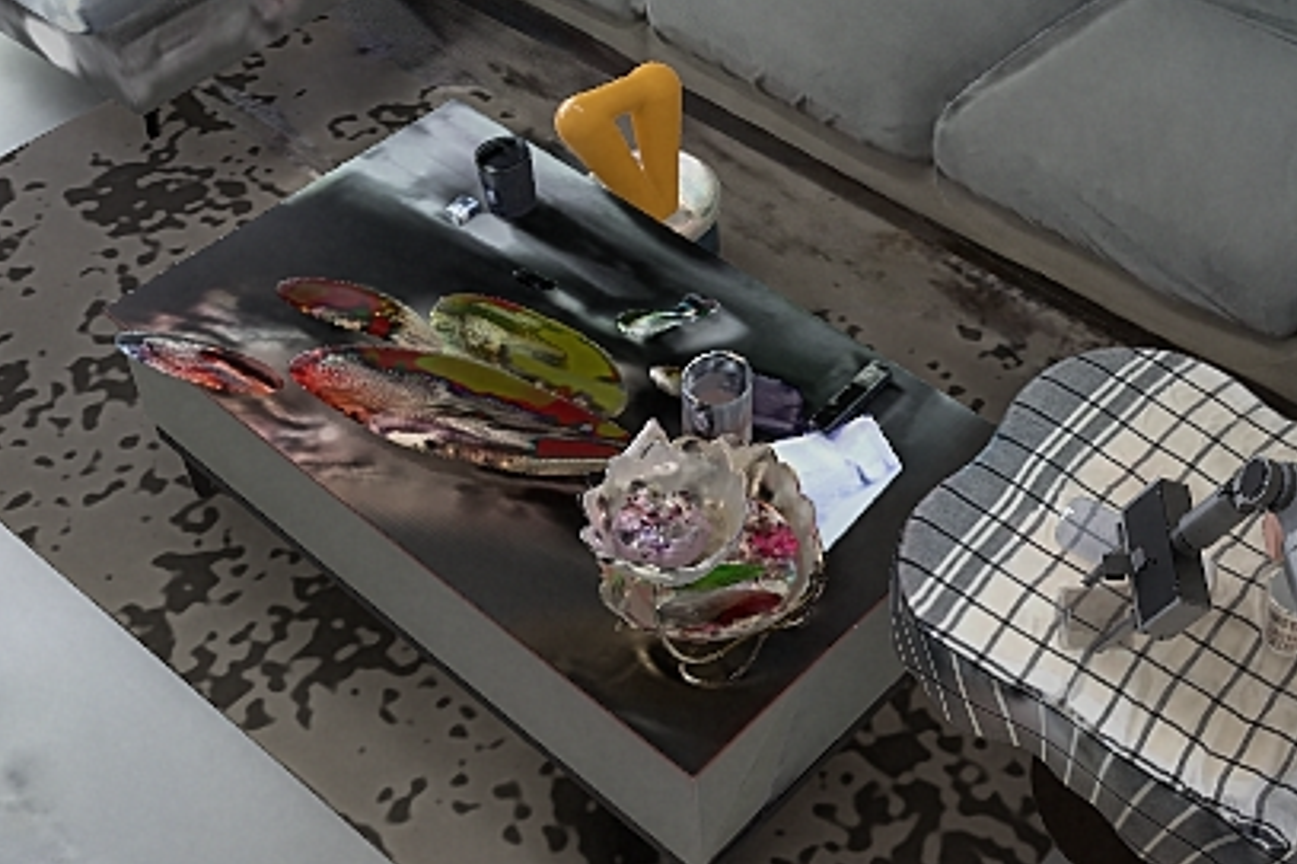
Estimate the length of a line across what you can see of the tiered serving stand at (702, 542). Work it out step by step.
Physical size: about 29.6 cm
Edge pixels: (618, 614), (793, 466)
Size in pixels = sqrt((793 - 618)^2 + (614 - 466)^2) = 229 px
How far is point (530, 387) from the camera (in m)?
2.622
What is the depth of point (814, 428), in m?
2.623
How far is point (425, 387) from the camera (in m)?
2.628
